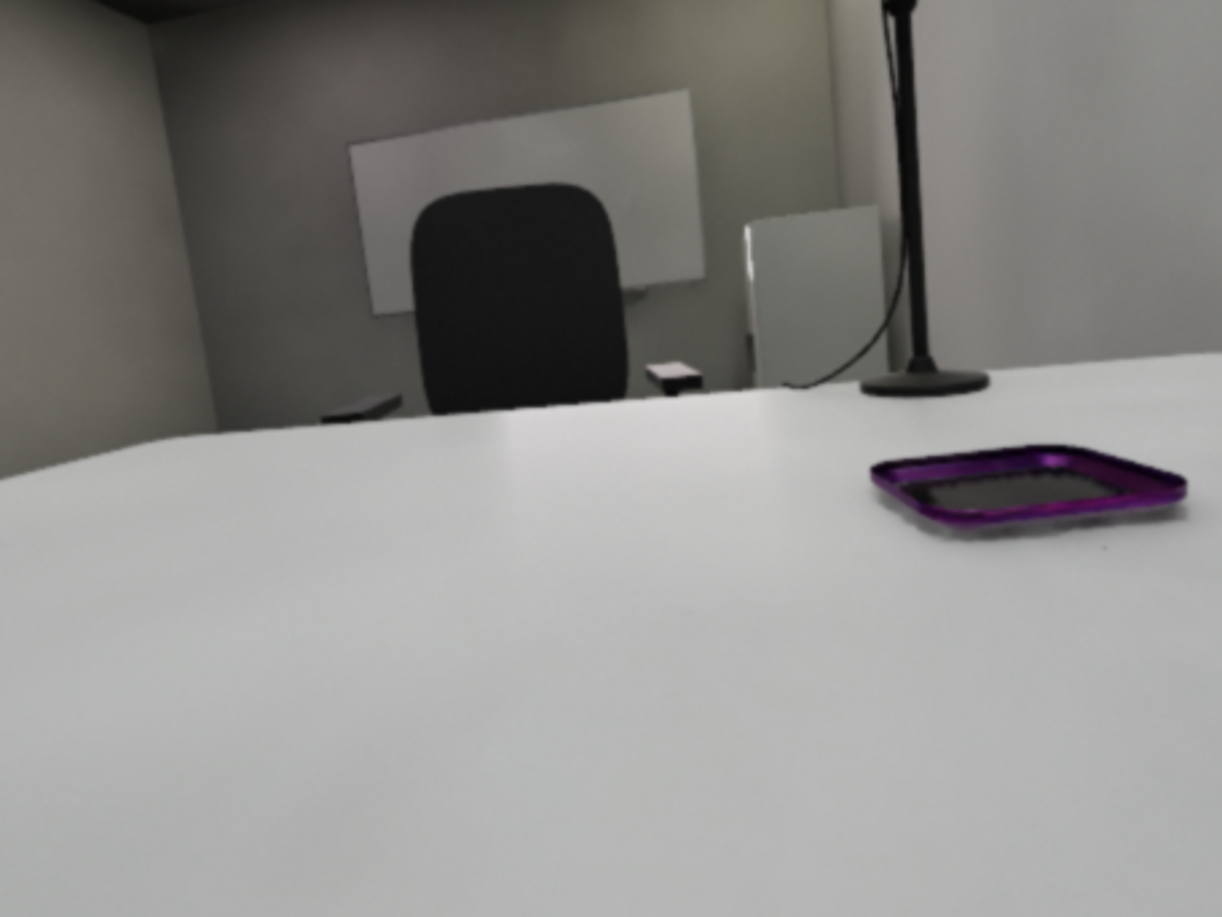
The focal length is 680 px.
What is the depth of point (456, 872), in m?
0.132
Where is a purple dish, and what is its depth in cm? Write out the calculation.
Pixel: (1089, 478)
Endpoints: (898, 498), (1162, 470)
Apparent size = sqrt((1162 - 898)^2 + (498 - 470)^2) = 265 px
True size: about 11.5 cm
Depth = focal length * true size / apparent size = 680 * 11.5 / 265 = 29.5 cm
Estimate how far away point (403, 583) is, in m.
0.285
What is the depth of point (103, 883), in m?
0.139
